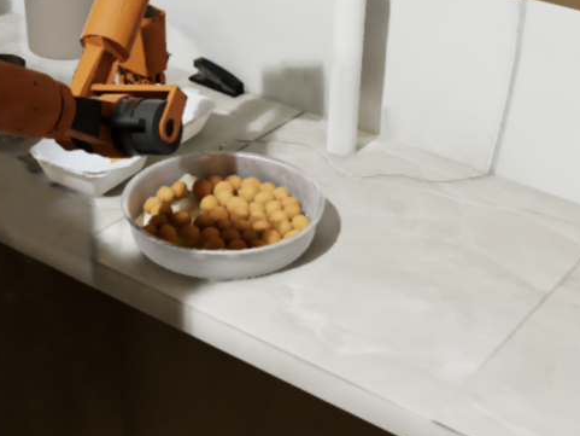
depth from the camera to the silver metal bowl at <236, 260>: 1.38 meters
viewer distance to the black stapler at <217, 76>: 1.88 meters
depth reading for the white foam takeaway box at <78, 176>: 1.55 meters
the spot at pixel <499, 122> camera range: 1.62 meters
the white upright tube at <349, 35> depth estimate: 1.61 meters
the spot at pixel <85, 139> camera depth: 1.19 meters
